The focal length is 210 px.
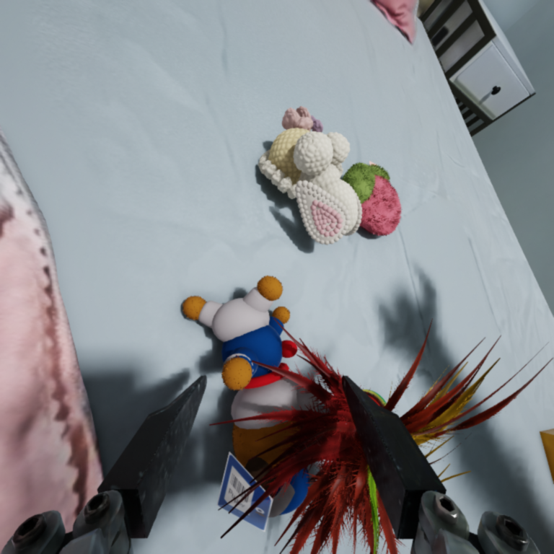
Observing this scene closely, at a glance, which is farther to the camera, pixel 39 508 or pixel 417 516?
pixel 39 508

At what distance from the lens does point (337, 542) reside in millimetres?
115

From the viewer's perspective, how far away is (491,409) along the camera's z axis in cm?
9.9

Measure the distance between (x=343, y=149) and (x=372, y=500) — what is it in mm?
242

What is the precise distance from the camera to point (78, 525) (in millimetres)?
53

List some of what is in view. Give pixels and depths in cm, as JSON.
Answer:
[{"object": "cream crochet bunny plush", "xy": [327, 218], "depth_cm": 18.9}]

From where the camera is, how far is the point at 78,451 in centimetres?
11.3

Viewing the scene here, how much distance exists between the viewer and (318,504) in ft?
0.40

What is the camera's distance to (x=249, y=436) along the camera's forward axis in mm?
118

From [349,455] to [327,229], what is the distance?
162mm

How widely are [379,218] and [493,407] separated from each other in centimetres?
20.3

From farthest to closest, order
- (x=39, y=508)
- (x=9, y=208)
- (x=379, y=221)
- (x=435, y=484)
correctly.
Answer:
(x=379, y=221), (x=9, y=208), (x=39, y=508), (x=435, y=484)

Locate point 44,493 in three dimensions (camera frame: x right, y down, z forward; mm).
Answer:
(-108, 100, 99)

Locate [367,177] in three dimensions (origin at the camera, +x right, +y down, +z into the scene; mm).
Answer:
(103, -113, 242)

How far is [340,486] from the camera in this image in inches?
4.59

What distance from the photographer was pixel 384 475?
2.90 inches

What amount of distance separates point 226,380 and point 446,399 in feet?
0.34

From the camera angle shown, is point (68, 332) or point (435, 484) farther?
point (68, 332)
